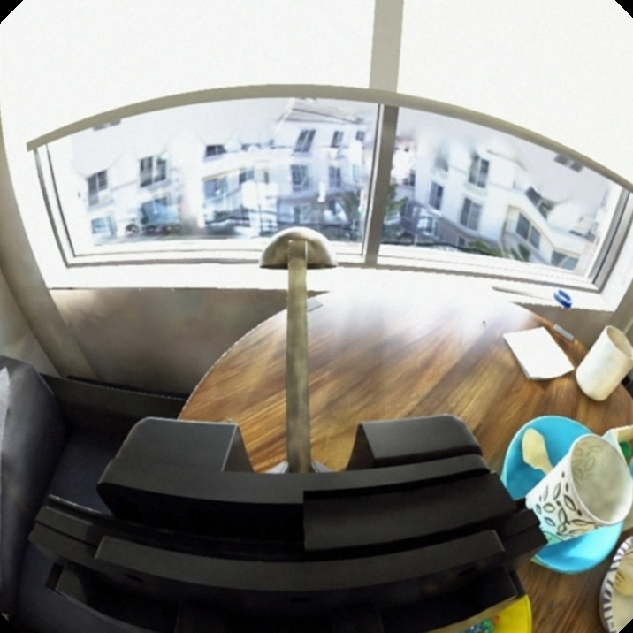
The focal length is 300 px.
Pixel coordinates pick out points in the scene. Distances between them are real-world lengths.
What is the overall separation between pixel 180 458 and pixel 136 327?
45.59 inches

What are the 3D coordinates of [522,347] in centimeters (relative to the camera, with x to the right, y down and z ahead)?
(35.1, 5.3, 42.3)

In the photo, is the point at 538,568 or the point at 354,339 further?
the point at 354,339

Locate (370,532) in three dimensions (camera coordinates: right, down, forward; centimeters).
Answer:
(0.6, 2.6, 2.9)

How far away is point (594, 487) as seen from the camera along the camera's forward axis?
6.40 inches

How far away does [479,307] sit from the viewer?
517 mm

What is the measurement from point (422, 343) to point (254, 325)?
25.95 inches

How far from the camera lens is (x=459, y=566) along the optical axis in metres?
0.022

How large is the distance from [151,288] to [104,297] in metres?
0.230

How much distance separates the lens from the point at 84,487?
0.730 m

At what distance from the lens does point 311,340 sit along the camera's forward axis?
0.424m

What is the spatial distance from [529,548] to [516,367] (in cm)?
46.9

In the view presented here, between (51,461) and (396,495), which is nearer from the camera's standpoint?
(396,495)

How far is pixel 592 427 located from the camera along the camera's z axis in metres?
0.294

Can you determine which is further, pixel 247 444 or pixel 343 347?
pixel 343 347

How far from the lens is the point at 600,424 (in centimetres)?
29.5

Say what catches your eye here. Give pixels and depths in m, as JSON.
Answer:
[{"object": "white napkin", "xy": [534, 349], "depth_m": 0.423}, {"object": "silver serving spoon", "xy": [312, 252], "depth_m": 0.208}, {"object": "paper cup", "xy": [566, 500], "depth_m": 0.140}, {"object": "cream cylindrical container", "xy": [606, 373], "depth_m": 0.302}]

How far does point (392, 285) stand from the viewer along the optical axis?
554 millimetres
